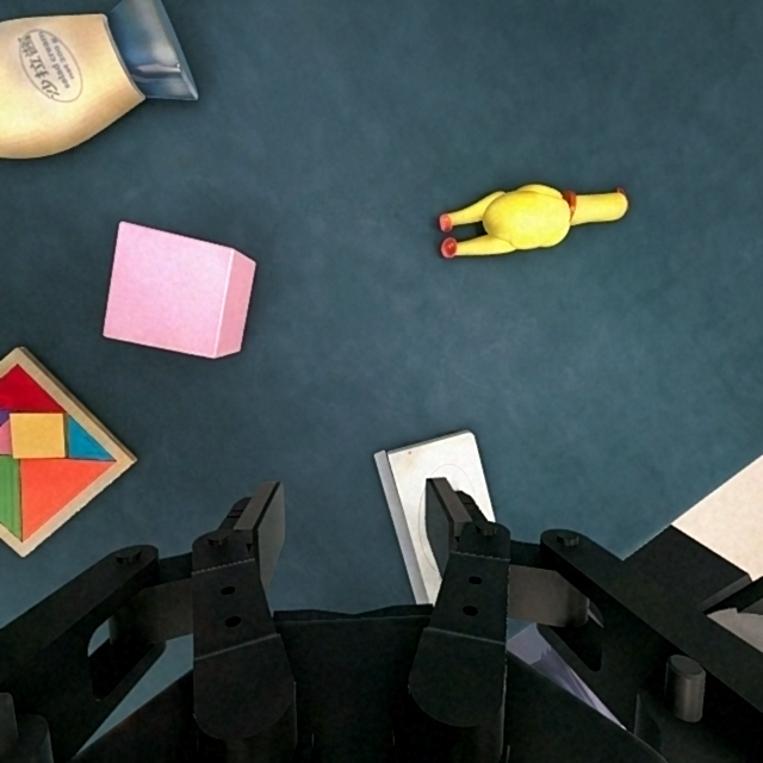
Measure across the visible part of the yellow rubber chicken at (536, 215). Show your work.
Physical size ≈ 14.4 cm
Edge pixels: (442, 229), (628, 203)
Size in pixels = sqrt((628 - 442)^2 + (229 - 203)^2) = 188 px
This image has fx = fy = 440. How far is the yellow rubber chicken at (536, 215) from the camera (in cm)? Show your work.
Distance from the camera = focal length * physical size / size in pixels = 440 * 14.4 / 188 = 33.7 cm
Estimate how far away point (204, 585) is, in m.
0.081
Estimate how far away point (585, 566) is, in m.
0.094
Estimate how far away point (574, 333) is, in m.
0.366
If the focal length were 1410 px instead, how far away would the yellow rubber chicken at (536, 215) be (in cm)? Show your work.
Distance from the camera = focal length * physical size / size in pixels = 1410 * 14.4 / 188 = 108.0 cm
